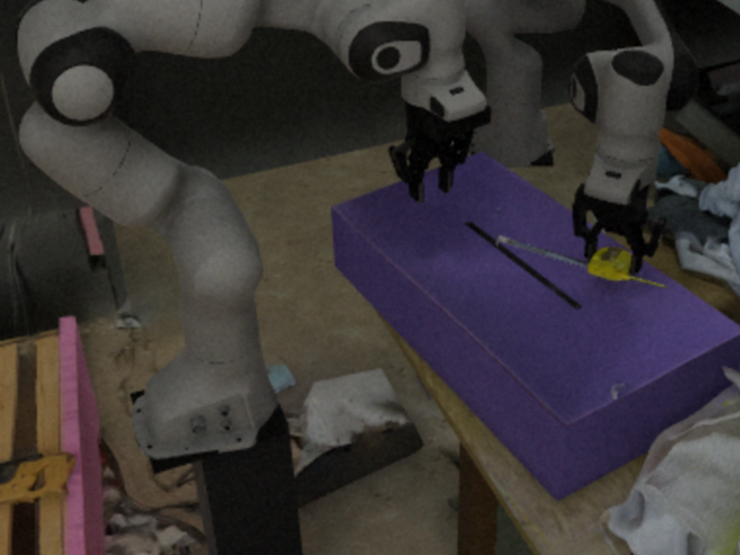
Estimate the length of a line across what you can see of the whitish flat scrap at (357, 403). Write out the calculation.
Physical size ≈ 24.9 cm
Edges: (300, 423), (394, 391)
Apparent size = sqrt((394 - 300)^2 + (423 - 391)^2) = 99 px
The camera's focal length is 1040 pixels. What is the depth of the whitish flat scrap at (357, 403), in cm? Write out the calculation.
Depth = focal length * physical size / apparent size = 1040 * 24.9 / 99 = 261.6 cm
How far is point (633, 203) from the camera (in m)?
1.43
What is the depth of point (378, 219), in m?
1.79
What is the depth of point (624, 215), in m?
1.44
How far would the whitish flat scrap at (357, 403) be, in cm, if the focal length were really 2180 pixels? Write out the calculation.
Depth = focal length * physical size / apparent size = 2180 * 24.9 / 99 = 548.3 cm
